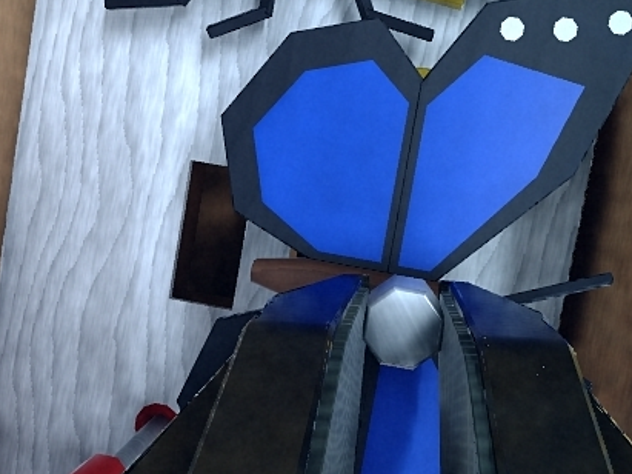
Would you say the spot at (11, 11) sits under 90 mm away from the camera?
no
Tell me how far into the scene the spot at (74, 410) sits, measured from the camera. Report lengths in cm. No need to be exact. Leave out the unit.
15
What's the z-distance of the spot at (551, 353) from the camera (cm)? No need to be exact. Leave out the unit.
5
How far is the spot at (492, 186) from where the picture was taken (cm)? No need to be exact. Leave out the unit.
9
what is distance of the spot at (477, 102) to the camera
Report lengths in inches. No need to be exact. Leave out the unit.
4
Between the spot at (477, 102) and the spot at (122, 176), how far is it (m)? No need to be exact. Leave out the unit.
0.08
